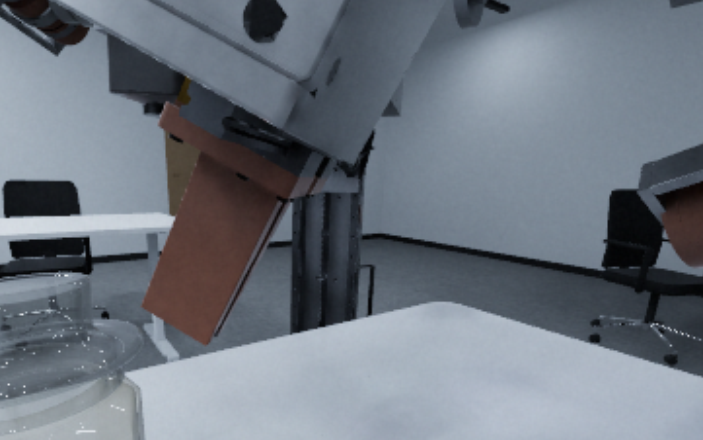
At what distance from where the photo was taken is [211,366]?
0.480m

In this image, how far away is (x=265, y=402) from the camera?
1.345ft

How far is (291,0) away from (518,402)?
51.1cm

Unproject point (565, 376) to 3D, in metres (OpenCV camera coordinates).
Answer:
(0.267, 0.211, 0.537)

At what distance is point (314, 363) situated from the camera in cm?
51.7

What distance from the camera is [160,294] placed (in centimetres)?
12.4

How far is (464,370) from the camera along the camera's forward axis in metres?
0.530

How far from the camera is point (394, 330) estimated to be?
0.664m

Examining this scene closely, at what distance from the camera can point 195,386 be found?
429 mm

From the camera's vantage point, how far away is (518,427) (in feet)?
1.342

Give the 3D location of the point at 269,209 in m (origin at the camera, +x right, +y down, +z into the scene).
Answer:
(-0.026, -0.001, 0.116)
